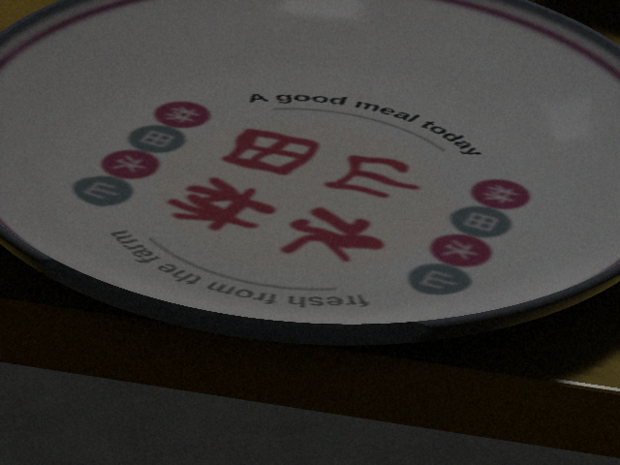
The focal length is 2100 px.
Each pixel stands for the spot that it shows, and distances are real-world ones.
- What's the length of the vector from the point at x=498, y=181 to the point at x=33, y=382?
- 122.2 cm
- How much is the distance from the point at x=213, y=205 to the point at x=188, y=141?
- 3.1 cm
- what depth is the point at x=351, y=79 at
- 55.1 cm
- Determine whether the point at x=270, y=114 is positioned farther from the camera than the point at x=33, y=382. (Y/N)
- N
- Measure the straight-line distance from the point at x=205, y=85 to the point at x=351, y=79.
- 3.8 cm
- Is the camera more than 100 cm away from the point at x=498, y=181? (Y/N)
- N
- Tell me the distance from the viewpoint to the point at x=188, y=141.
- 51.8 cm
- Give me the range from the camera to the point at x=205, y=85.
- 54.4 cm
